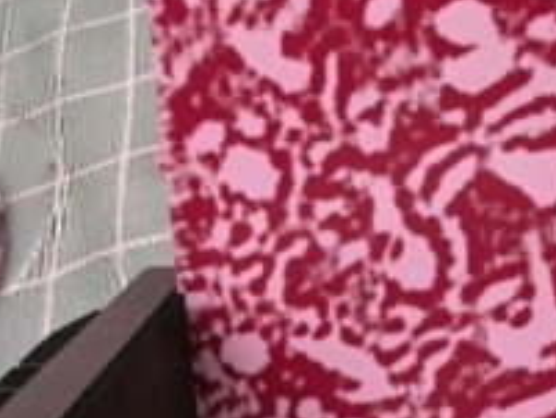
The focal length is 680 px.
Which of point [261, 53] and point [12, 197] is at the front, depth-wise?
Point [261, 53]
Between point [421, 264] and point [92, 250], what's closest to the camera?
Point [421, 264]
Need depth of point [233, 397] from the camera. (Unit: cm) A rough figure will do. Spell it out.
Eight centimetres
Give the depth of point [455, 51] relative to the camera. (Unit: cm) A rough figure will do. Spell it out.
Six centimetres
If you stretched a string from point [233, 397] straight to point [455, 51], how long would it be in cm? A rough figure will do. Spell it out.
Four centimetres
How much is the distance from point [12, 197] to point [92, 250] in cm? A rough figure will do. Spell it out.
Six centimetres
